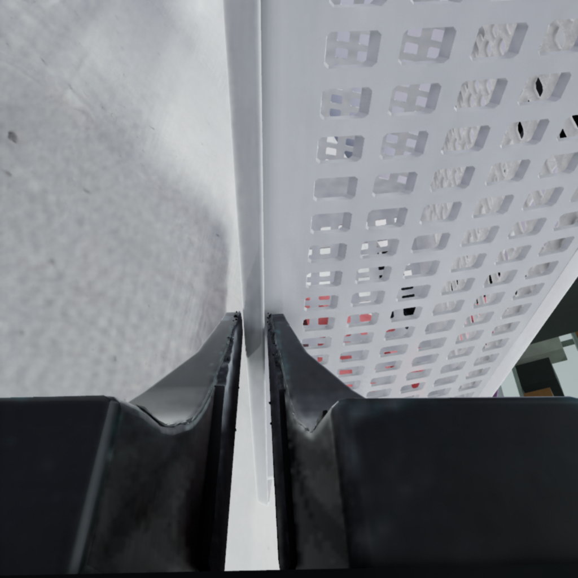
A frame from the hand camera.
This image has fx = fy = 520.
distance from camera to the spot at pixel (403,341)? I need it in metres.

0.174 m, roughly.

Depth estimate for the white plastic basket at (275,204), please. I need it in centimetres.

The white plastic basket at (275,204) sits about 11.8 cm away.

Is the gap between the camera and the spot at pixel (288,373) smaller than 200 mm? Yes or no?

Yes.

